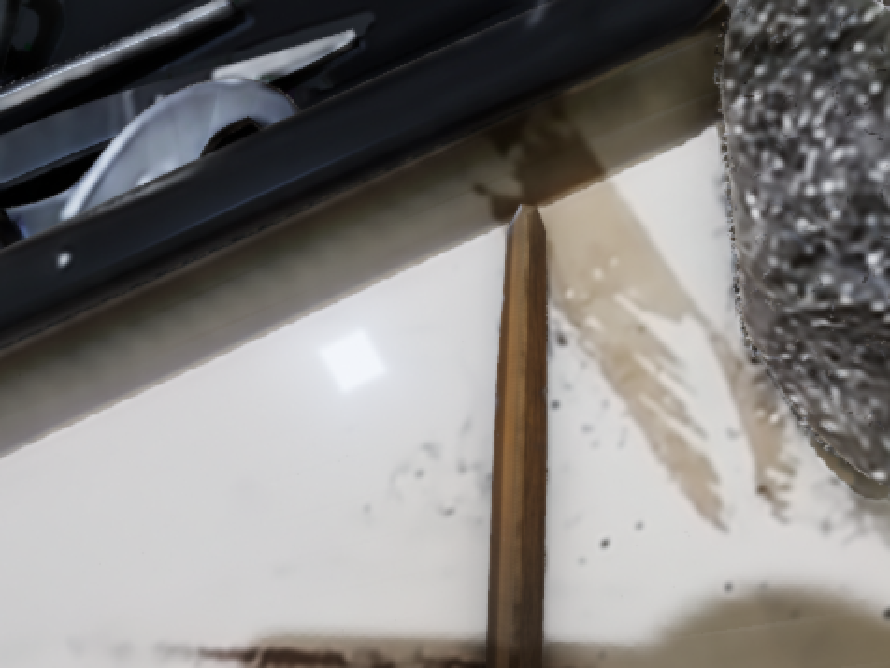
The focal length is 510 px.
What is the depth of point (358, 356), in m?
0.135
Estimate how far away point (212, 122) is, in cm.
12.0
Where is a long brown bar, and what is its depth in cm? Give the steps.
Location: (524, 489)
Opposite edges: (490, 565), (543, 567)
Span in pixels = sqrt((543 - 490)^2 + (567 - 565)^2) = 53 px
Real span: about 1.3 cm
Distance from the camera = focal length * real span / span in pixels = 510 * 1.3 / 53 = 12.5 cm
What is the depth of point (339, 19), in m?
0.131
